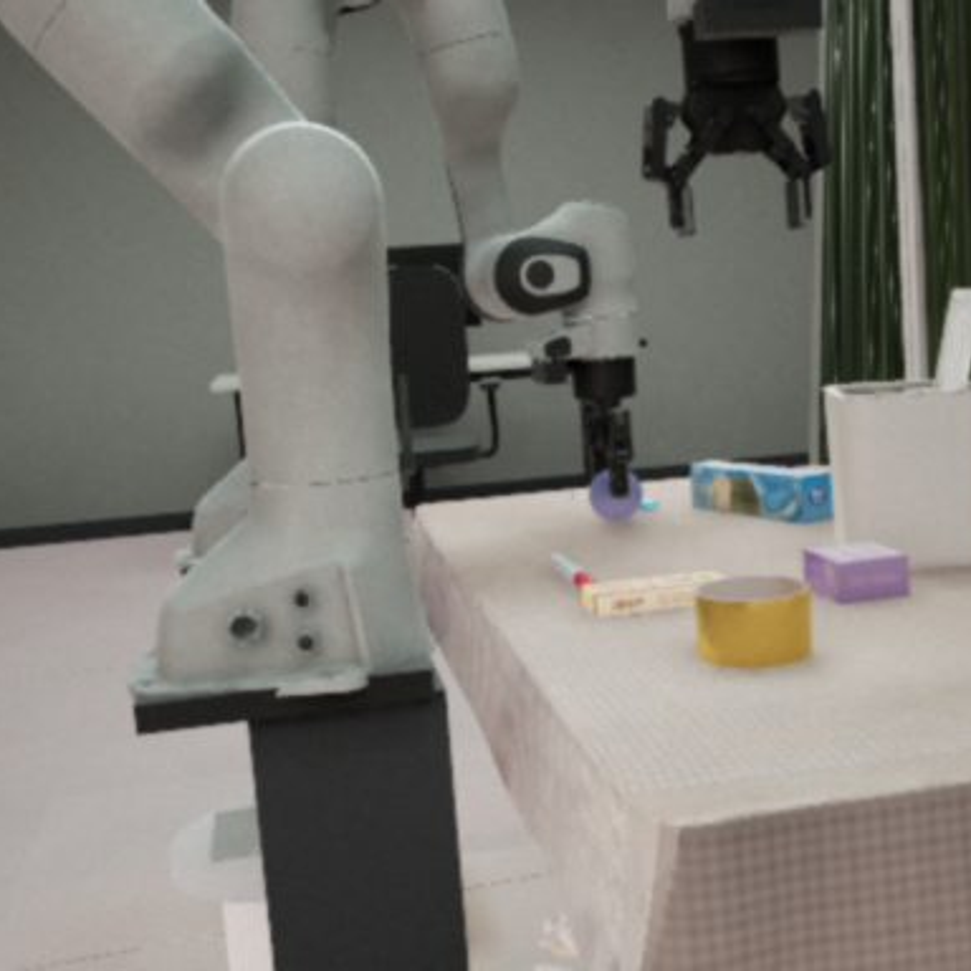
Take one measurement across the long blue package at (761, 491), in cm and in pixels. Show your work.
True span ≈ 6.1 cm
Edges: (759, 518), (764, 465)
Apparent span = √((764 − 759)² + (518 − 465)²) = 53 px
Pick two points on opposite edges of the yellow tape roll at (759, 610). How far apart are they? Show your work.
True span ≈ 8.4 cm
Edges: (696, 622), (811, 622)
Apparent span = 811 − 696 = 115 px
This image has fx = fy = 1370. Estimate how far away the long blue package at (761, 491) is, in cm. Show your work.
Distance = focal length × true span ÷ apparent span = 1370 × 6.1 ÷ 53 = 157.7 cm
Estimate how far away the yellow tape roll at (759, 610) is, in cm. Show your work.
Distance = focal length × true span ÷ apparent span = 1370 × 8.4 ÷ 115 = 100.1 cm
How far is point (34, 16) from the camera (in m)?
0.895
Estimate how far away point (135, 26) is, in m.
0.898
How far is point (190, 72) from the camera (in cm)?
91.5
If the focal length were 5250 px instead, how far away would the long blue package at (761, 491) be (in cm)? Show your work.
Distance = focal length × true span ÷ apparent span = 5250 × 6.1 ÷ 53 = 604.2 cm
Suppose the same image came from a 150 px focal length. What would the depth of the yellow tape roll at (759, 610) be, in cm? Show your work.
Distance = focal length × true span ÷ apparent span = 150 × 8.4 ÷ 115 = 11.0 cm
